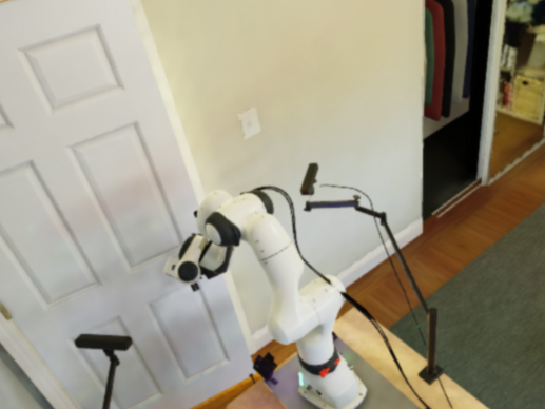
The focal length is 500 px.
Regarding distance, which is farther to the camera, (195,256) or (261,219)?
(195,256)

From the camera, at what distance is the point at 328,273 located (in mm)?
2900

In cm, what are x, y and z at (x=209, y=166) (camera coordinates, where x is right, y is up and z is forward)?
(-26.2, 16.1, 208.3)

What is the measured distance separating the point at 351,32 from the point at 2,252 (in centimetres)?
164.8

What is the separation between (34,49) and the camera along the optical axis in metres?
1.436

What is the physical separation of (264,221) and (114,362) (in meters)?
0.640

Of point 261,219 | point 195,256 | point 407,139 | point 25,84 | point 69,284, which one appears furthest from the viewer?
point 407,139

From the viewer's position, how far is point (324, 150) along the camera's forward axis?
2.441 m

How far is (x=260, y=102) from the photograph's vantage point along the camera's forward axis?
2097 millimetres

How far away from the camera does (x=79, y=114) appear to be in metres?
1.572

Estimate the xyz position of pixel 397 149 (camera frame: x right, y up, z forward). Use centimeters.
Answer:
(69.6, 30.9, 278.0)

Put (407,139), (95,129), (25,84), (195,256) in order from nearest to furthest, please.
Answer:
1. (25,84)
2. (95,129)
3. (195,256)
4. (407,139)

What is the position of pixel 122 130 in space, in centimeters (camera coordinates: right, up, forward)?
(-49.8, 24.8, 167.1)

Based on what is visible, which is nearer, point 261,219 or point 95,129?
point 261,219

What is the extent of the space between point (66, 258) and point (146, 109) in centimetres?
62.5

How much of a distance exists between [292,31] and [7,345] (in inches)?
64.04

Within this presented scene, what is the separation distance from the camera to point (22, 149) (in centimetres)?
155.1

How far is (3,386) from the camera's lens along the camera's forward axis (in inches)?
67.23

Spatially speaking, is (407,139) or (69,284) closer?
(69,284)

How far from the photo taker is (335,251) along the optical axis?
2.850 meters

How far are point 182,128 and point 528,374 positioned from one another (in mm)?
1992

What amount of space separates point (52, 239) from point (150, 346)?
0.715m

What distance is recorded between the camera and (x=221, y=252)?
1706 mm
